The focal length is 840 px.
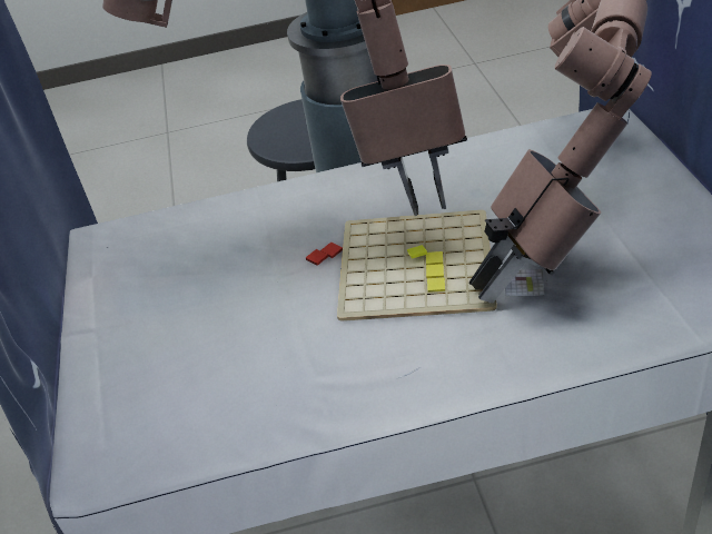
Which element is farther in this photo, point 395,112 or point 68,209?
point 68,209

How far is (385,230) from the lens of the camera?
132.7 centimetres

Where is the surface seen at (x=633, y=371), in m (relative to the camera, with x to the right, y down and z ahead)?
(0.348, 0.130, 1.059)

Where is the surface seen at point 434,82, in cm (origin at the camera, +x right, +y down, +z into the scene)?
(10.1, -23.8, 109.3)

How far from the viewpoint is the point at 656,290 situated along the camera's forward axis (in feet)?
3.81

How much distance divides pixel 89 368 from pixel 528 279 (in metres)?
0.64

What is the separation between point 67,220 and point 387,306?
624mm

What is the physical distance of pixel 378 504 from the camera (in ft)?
5.97

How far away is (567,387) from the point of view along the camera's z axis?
1.05 metres

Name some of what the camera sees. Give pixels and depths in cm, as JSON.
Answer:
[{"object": "beige grid board", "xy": [393, 289], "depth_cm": 122.4}]

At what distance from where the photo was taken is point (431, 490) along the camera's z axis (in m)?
1.83

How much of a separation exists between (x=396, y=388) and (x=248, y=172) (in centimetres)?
190.0

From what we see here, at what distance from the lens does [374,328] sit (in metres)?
1.18

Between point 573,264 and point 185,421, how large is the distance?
1.928 ft

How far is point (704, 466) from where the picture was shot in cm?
133.9

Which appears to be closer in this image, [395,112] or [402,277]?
[395,112]

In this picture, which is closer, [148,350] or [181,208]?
[148,350]

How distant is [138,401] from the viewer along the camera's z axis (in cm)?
112.9
